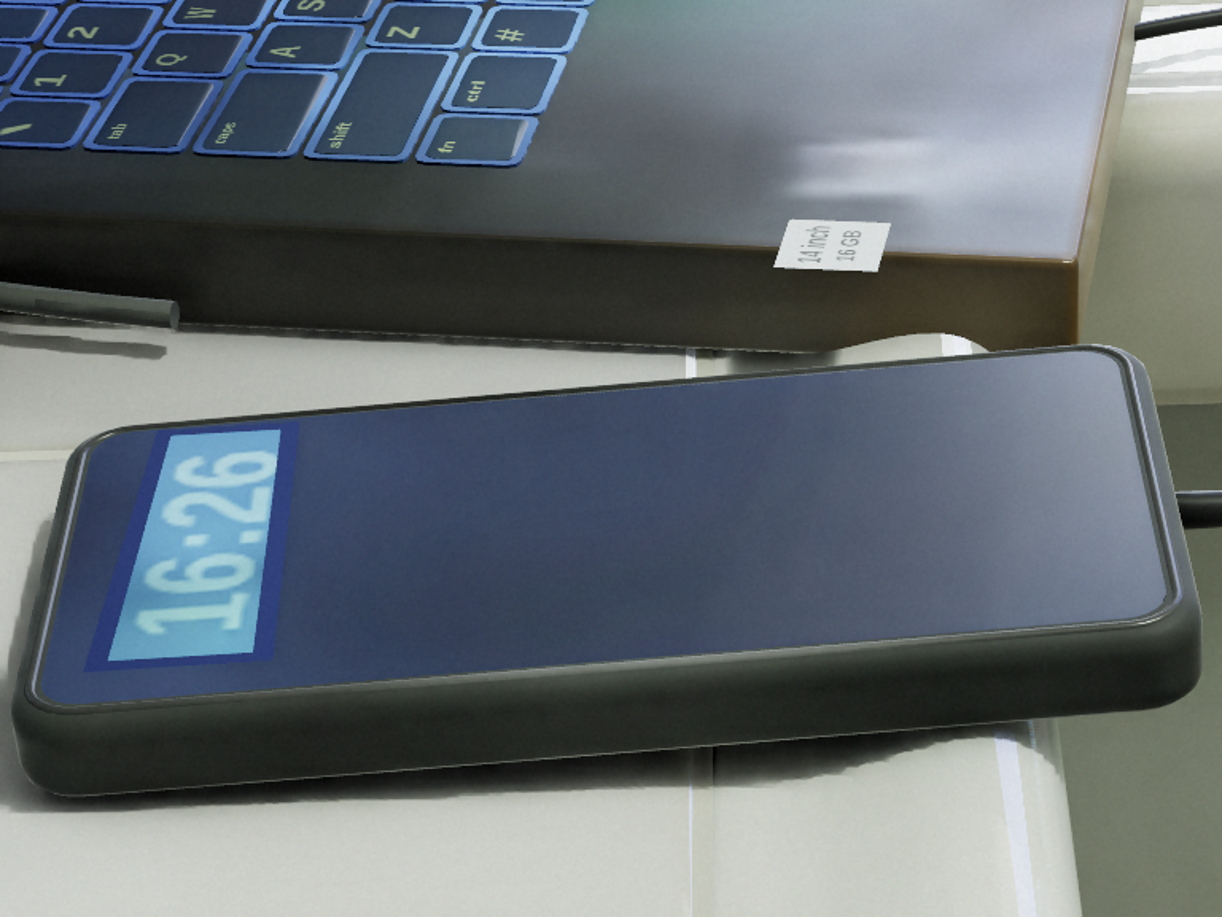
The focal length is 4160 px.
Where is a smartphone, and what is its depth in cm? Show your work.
Pixel: (778, 494)
Edge pixels: (31, 615), (1182, 522)
Size in the image = √((1182 - 31)² + (615 - 522)²) = 1155 px
Physical size ≈ 15.9 cm
Depth = focal length × physical size / size in the image = 4160 × 15.9 / 1155 = 57.3 cm
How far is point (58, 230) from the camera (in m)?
0.669
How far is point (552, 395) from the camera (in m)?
0.615
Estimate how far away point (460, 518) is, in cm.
58.6
